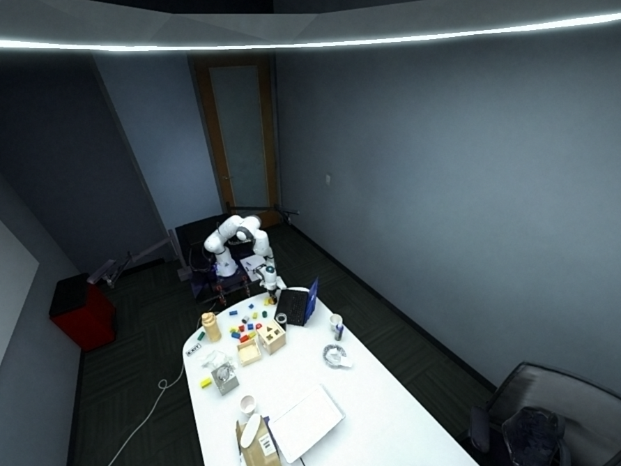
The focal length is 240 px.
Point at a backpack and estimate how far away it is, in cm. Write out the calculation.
Position in the image: (524, 445)
Edges: (509, 455), (567, 446)
Apparent size = √((567 − 509)² + (455 − 446)²) = 59 px
Actual size ≈ 29.9 cm
Distance from the camera = focal length × actual size ÷ apparent size = 240 × 29.9 ÷ 59 = 121.6 cm
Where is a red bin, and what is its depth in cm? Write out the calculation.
Position in the image: (83, 300)
Edges: (57, 281), (106, 344)
Apparent size = √((106 − 57)² + (344 − 281)²) = 80 px
Actual size ≈ 77.7 cm
Distance from the camera = focal length × actual size ÷ apparent size = 240 × 77.7 ÷ 80 = 233.1 cm
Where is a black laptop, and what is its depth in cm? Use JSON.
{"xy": [299, 307], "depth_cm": 187.9}
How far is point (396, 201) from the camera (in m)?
2.128
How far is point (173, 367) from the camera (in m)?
2.265
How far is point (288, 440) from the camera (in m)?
1.145
